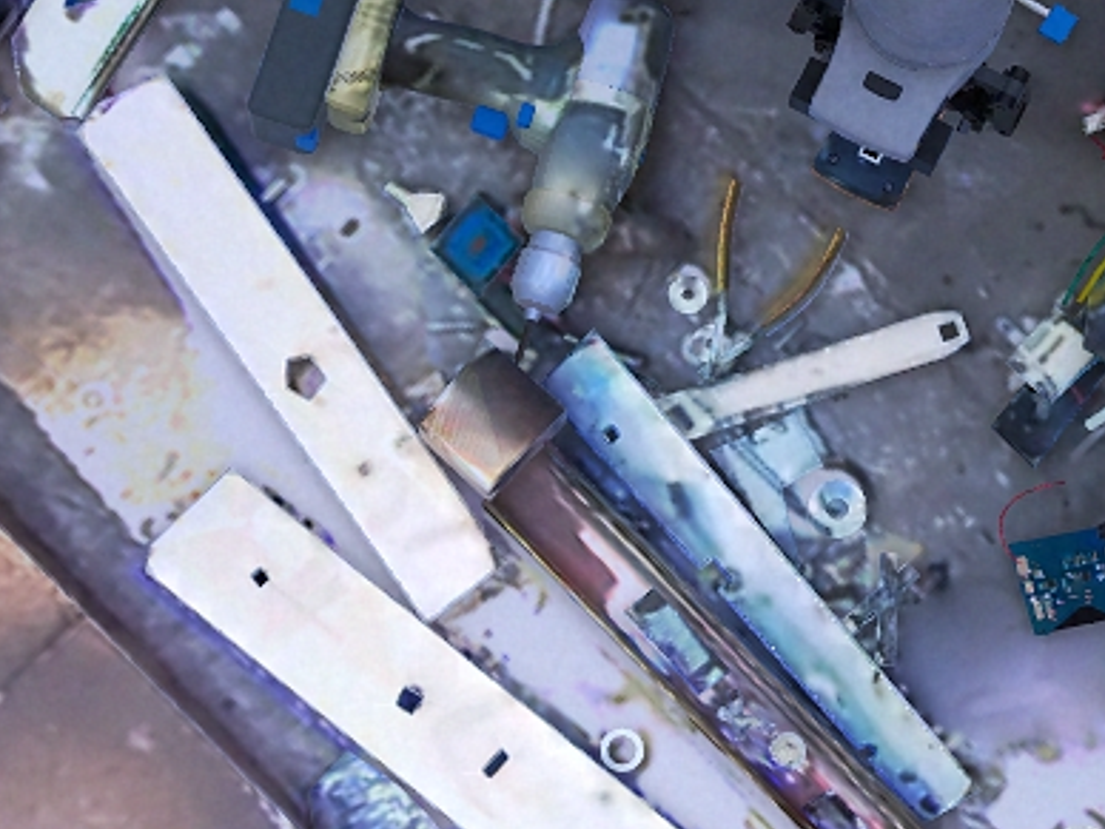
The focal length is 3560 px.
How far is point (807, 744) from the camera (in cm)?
216.2
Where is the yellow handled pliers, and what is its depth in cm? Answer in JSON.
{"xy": [704, 374], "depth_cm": 219.2}
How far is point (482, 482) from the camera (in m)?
2.156
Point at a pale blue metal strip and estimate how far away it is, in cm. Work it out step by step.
Pixel: (596, 394)
Endpoints: (565, 356), (946, 808)
Size in the image = sqrt((946 - 565)^2 + (808 - 356)^2) = 591 px
True size ≈ 36.1 cm
Distance from the camera = focal length * true size / size in the image = 3560 * 36.1 / 591 = 217.5 cm
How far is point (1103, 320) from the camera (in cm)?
215.9
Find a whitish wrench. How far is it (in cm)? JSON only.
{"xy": [838, 368], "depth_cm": 219.2}
